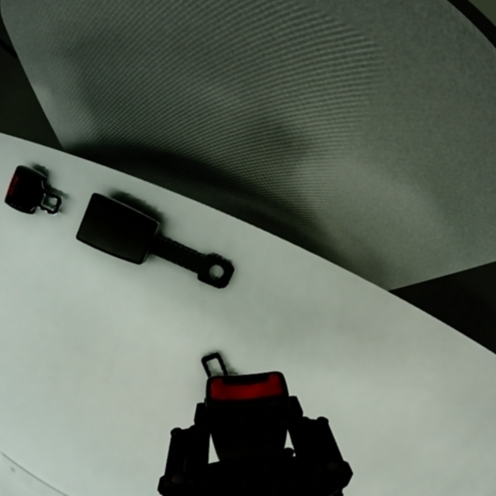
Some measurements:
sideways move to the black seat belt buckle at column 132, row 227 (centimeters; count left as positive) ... 9.9
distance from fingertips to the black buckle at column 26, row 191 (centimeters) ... 30.7
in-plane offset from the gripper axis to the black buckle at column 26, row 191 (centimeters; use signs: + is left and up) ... [23.7, 16.7]
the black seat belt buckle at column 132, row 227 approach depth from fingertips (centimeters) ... 9.3
